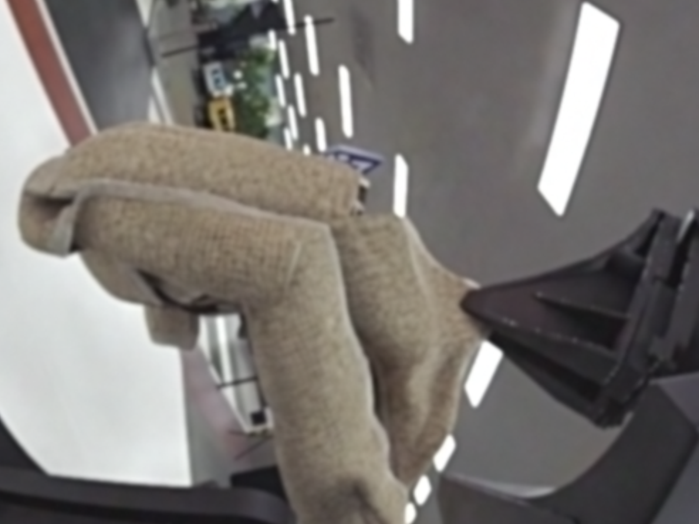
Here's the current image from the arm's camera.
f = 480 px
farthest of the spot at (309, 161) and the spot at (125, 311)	the spot at (125, 311)
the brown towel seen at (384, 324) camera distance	18 cm
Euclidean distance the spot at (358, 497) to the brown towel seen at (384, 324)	6 cm
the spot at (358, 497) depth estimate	16 cm
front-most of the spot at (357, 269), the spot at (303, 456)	the spot at (303, 456)
